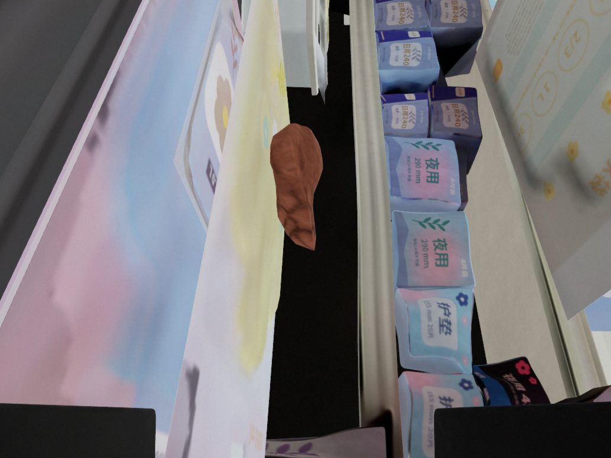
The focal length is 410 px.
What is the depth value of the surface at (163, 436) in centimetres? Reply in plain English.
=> Its depth is about 19.7cm.
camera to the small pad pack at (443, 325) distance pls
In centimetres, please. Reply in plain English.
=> 54.5cm, roughly.
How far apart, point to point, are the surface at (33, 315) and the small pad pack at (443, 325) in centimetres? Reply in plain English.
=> Close to 51.3cm.
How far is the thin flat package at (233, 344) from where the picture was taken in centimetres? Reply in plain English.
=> 18.0cm.
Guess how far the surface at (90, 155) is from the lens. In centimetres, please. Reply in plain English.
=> I'd say 14.0cm.
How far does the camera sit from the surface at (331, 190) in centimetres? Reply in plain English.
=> 111.7cm from the camera.
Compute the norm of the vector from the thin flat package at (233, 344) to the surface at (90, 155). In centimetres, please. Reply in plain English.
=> About 9.5cm.
